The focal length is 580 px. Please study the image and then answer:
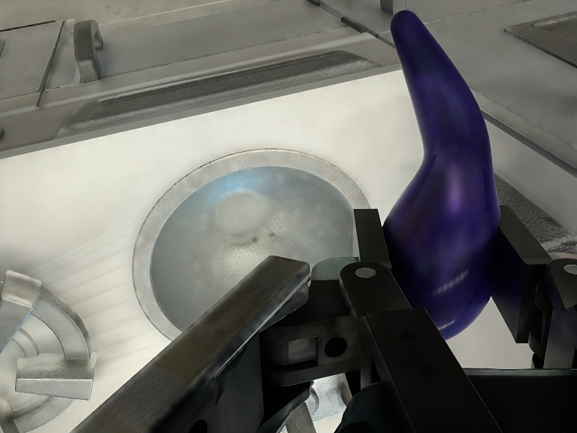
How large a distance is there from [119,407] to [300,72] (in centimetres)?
30.7

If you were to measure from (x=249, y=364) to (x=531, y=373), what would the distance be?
5.0 centimetres

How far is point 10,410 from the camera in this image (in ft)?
1.263

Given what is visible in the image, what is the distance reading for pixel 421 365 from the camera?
0.295 ft

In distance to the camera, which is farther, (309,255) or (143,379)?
(309,255)

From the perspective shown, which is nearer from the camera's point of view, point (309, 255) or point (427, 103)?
point (427, 103)

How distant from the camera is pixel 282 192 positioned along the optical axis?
1.413 ft

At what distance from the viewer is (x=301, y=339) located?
0.121 m

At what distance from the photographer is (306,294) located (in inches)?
4.65

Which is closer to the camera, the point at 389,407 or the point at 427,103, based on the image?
the point at 389,407

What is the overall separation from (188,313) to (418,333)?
0.328 m

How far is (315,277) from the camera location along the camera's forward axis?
13.7cm

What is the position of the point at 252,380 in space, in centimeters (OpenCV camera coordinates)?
(-0.7, 3.1, 11.1)

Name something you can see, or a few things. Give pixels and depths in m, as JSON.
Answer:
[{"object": "cabinet door", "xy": [145, 49], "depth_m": 0.483}, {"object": "purple eggplant", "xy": [426, 237], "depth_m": 0.146}]

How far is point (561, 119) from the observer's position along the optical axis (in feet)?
0.877

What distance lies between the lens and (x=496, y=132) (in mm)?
293

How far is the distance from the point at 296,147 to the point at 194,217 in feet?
0.366

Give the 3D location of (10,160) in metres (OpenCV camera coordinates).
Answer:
(-0.148, -0.030, 0.310)
